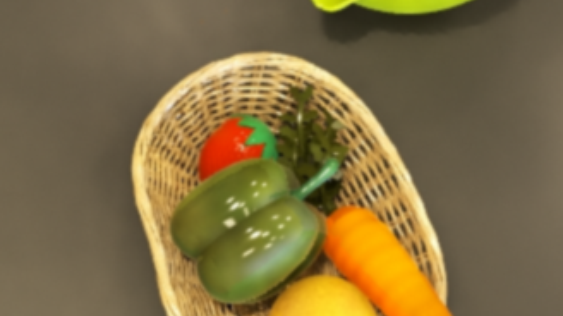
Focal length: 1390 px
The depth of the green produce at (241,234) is 77.0 centimetres.
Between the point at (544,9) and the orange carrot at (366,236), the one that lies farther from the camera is the point at (544,9).
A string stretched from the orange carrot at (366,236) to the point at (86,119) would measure 19.8 centimetres.
